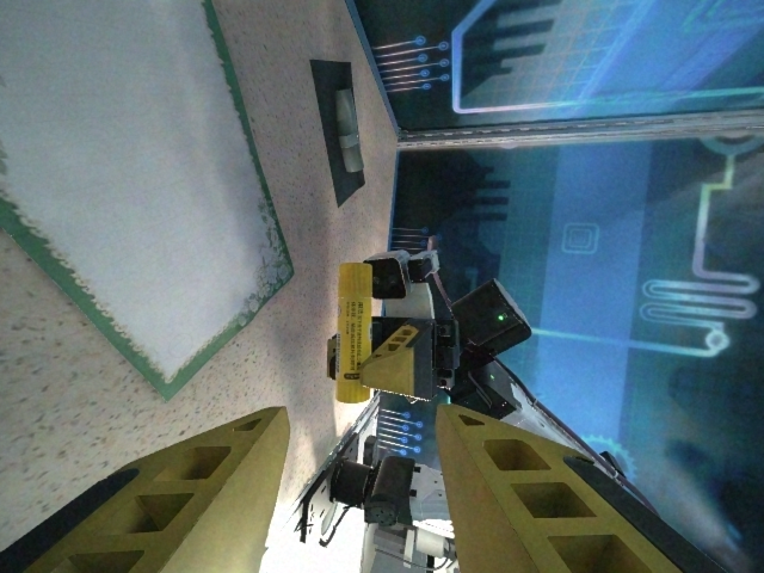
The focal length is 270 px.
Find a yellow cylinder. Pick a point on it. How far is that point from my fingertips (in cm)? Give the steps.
Where the fingertips would meet: at (363, 419), depth ≈ 8.8 cm
Yellow cylinder: at (352, 284), depth ≈ 18.5 cm
Ahead = object depth − fingertip depth = 18.5 − 8.8 = 9.7 cm
Right of the fingertips ≈ -1.4 cm
Down from the fingertips ≈ -4.5 cm
Total distance = √(ahead² + right² + down²) = √(9.7² + (-1.4)² + (-4.5)²) = 10.8 cm
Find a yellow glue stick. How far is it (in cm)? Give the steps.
Position in the image: (346, 386)
Opposite edges: (353, 297), (353, 403)
Apparent span = 403 − 297 = 106 px
Physical span ≈ 7.1 cm
Distance = focal length × physical span ÷ apparent span = 270 × 7.1 ÷ 106 = 18.1 cm
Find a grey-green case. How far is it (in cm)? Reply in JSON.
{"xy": [349, 130], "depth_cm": 37.6}
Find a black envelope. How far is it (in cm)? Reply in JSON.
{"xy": [338, 79], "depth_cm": 37.1}
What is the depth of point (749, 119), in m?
0.553
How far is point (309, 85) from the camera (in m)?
0.312
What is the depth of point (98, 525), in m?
0.043
